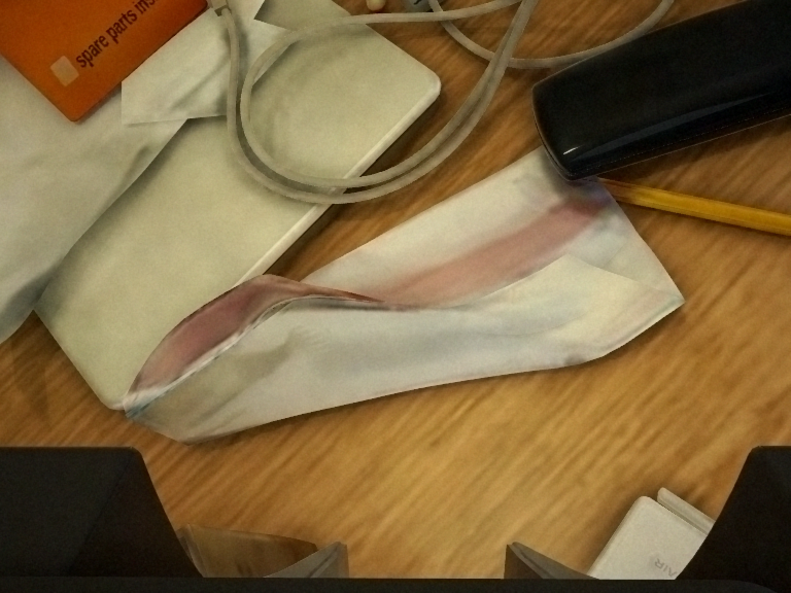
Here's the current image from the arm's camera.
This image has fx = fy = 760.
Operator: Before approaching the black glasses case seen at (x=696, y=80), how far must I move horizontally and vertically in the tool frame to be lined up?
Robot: 4.4in to the right, 1.7in up
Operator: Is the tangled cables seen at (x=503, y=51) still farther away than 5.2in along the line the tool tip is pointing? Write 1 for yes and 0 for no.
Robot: 1
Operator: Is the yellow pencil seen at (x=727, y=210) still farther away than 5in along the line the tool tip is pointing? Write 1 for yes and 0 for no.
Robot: 1
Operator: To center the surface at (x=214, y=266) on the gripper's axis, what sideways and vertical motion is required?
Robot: 3.7in to the left, 1.7in down
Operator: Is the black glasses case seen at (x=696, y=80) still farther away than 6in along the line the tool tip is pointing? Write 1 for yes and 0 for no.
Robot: 1
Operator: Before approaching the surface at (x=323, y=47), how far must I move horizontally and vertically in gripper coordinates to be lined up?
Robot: 1.9in to the left, 1.4in up
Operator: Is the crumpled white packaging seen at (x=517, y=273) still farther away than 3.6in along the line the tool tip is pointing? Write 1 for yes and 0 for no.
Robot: 1
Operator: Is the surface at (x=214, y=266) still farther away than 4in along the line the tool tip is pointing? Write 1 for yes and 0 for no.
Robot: 1
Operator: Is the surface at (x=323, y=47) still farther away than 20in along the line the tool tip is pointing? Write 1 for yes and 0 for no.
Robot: 0
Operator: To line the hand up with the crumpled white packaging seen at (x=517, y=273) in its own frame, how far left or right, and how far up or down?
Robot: 1.7in to the right, 1.3in down
